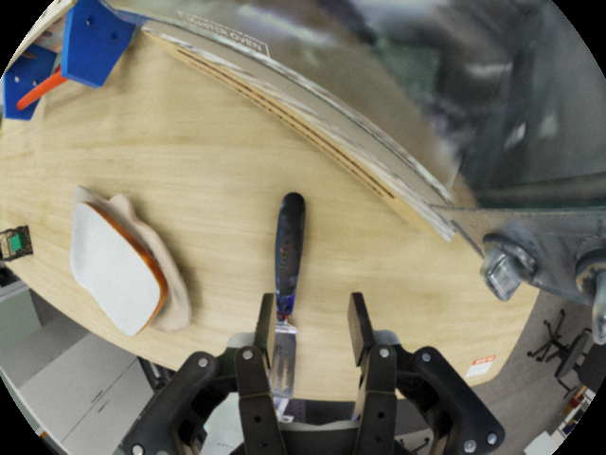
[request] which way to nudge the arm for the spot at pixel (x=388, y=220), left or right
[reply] Right.
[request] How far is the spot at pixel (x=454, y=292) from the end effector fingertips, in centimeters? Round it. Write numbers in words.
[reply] Nineteen centimetres.
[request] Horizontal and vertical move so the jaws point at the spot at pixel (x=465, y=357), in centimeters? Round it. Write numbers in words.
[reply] Right by twenty-two centimetres, down by seventeen centimetres.
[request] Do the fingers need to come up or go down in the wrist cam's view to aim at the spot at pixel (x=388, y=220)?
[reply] Up.
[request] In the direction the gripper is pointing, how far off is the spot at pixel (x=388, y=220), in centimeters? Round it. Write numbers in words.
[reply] Nine centimetres.
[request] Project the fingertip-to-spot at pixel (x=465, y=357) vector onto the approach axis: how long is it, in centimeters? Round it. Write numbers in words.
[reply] Three centimetres.
